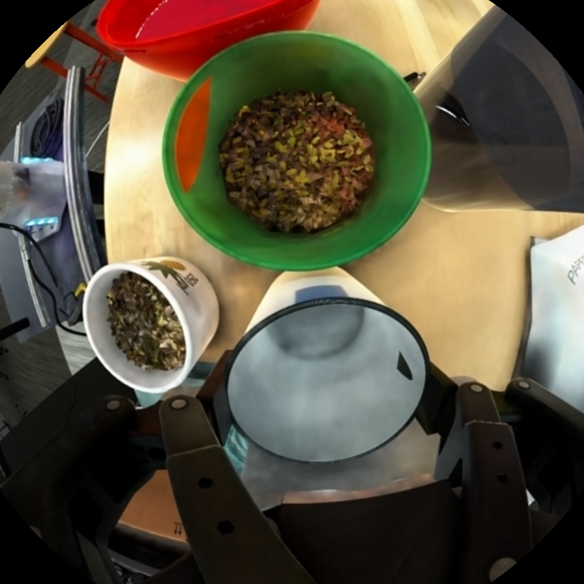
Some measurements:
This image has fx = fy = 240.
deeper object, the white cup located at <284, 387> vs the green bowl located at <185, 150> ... white cup
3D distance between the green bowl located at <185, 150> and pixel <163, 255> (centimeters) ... 8.7
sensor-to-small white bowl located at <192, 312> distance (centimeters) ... 12.1
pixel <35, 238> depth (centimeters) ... 32.6
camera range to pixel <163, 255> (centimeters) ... 15.9
